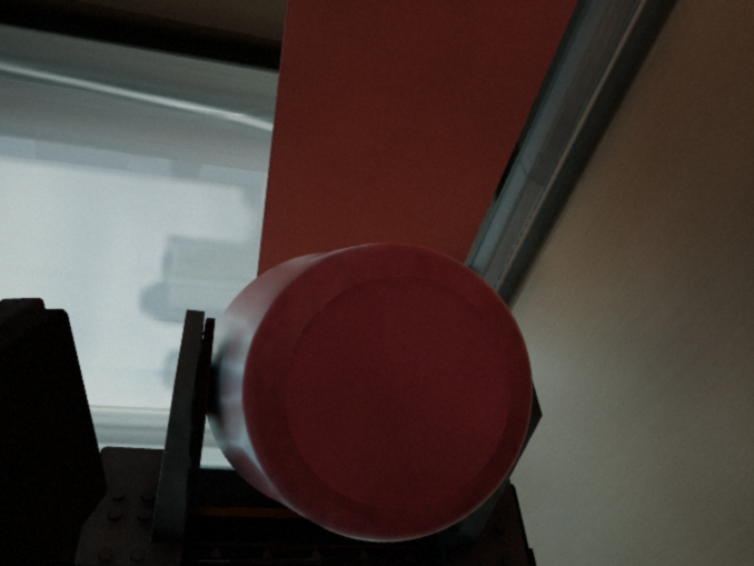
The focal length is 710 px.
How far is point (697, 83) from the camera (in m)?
0.673
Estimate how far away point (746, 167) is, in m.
0.595
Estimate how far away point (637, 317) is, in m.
0.738
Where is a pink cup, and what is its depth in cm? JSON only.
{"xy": [334, 358], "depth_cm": 12.7}
